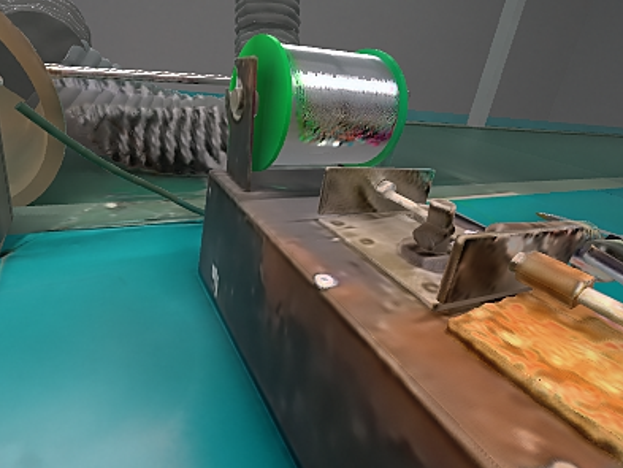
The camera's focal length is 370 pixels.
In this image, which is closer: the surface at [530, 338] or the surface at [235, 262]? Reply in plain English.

Between the surface at [235, 262] and the surface at [530, 338], the nearer to the camera turns out to be the surface at [530, 338].

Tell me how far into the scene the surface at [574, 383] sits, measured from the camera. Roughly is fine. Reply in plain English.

The distance from the camera to the surface at [574, 383] comes out to 0.09 m.

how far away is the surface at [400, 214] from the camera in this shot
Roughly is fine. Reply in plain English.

In this image, the depth of the surface at [400, 214] is roughly 0.18 m.

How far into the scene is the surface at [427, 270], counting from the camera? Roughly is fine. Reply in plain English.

In this image, the depth of the surface at [427, 270] is roughly 0.13 m.

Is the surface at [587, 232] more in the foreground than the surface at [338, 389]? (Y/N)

N

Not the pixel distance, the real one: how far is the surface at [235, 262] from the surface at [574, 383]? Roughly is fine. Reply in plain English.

The distance from the surface at [235, 262] to the surface at [574, 383] is 0.12 m.

